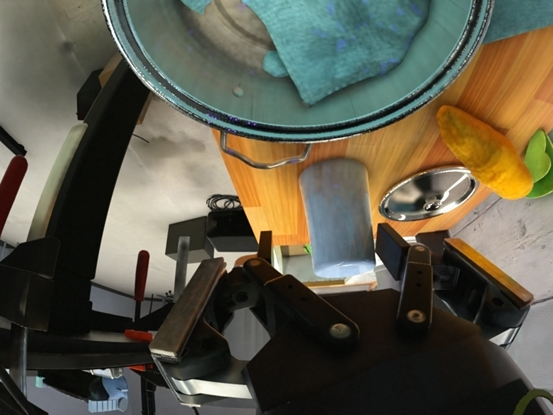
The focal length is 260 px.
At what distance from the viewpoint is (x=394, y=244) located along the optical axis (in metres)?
0.135

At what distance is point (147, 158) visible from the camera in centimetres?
102.9

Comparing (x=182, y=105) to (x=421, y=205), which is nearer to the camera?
(x=182, y=105)

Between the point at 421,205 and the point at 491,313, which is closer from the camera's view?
the point at 491,313

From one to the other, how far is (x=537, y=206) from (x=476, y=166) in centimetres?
10.4

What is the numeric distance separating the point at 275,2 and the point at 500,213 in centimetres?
26.3

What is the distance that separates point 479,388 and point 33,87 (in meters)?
1.164

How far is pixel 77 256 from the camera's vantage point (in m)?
0.254

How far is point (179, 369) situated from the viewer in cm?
6.3

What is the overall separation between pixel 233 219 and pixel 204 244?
0.771ft

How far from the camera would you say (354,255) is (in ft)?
0.448

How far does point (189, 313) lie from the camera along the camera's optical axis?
8.0cm

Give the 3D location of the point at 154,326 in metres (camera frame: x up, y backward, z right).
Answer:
(-0.174, -0.329, -0.179)

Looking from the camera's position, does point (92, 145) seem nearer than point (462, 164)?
No

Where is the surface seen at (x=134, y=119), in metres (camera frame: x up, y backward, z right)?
(0.154, -0.398, -0.250)

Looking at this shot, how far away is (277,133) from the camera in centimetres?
8.9

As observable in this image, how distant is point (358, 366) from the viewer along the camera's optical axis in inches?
2.42
